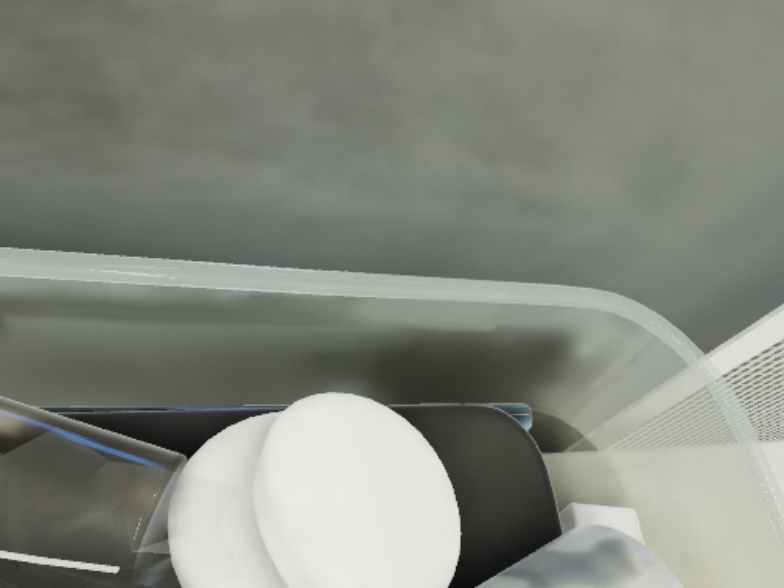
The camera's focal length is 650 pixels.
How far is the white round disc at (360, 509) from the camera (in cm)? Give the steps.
True size ~ 2.8 cm
Edges: (275, 566), (438, 458)
Size in pixels = sqrt((438 - 275)**2 + (566 - 458)**2) = 196 px
Distance from the camera = focal length * true size / size in pixels = 650 * 2.8 / 196 = 9.3 cm
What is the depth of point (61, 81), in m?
0.09
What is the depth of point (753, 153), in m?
0.11
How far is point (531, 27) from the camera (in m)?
0.09
